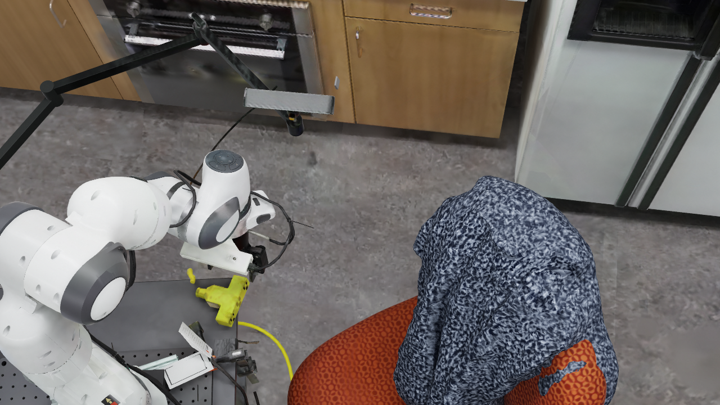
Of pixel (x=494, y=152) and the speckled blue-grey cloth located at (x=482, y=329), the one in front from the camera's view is the speckled blue-grey cloth located at (x=482, y=329).
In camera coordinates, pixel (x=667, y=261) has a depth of 2.74m.
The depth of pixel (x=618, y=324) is 2.67m.
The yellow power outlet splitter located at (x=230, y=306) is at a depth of 1.91m.
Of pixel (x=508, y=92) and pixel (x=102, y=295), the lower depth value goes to pixel (x=102, y=295).
